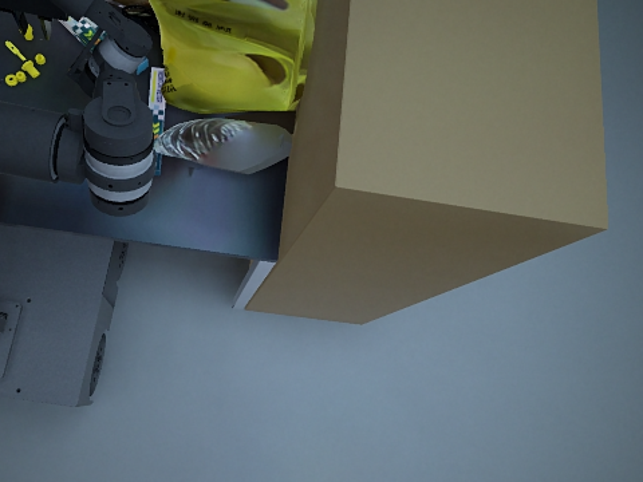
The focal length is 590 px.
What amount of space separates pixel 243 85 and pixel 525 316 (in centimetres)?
138.4

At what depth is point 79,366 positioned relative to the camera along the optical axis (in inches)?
56.45

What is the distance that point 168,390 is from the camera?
1781mm

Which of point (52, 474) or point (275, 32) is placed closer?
point (275, 32)

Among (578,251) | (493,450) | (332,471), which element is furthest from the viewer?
(578,251)

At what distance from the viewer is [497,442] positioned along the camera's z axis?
1981mm

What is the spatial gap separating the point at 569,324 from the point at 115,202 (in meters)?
1.831

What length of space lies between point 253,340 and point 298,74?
995 millimetres

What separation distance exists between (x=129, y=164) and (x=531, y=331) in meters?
1.746

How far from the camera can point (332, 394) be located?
6.218 ft

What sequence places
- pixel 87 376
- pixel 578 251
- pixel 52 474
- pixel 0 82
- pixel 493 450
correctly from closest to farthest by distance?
pixel 0 82, pixel 87 376, pixel 52 474, pixel 493 450, pixel 578 251

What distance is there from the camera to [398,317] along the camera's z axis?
201.1 centimetres

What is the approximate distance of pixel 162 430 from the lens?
1.749 m

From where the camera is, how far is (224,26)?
46.14 inches

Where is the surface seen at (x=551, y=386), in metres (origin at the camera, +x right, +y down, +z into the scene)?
(0.787, 0.500, 2.075)

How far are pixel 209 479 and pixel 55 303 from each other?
71.9 centimetres

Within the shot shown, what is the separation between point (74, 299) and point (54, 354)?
0.475 feet

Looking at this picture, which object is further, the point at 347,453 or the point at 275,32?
the point at 347,453

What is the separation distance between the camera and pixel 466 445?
195.5cm

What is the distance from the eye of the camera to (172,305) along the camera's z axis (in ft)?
6.062

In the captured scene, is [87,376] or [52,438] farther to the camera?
[52,438]

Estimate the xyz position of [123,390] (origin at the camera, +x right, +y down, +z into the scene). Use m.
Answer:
(-0.605, 0.457, 1.751)

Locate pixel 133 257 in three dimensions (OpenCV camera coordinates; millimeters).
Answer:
(-610, 54, 1857)
